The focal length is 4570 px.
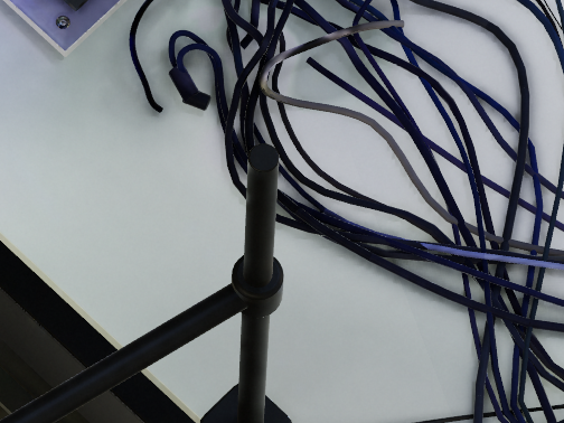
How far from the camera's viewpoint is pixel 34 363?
16.751 feet

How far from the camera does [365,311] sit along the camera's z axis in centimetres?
444.1

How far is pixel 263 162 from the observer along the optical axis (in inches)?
146.95

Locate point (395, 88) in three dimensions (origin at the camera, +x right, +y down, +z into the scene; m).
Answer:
(0.112, -0.121, 4.523)

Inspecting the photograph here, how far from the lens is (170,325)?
13.085 feet

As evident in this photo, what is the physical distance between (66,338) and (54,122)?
50.1cm

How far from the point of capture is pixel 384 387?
4.414m

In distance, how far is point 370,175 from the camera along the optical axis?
14.733 ft

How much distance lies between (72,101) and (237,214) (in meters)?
0.202

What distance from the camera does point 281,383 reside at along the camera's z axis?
14.479 ft

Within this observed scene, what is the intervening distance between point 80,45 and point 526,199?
18.43 inches

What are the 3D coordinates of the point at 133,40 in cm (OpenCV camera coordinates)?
(-14.5, -16.7, 448.8)

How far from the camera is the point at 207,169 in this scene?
4.489 m

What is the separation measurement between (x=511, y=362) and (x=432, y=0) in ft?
1.251

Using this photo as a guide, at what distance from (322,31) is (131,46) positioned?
0.646 ft

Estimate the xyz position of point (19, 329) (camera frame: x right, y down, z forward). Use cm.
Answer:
(-28.9, 13.0, 504.0)

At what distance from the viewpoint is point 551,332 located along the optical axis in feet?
14.558
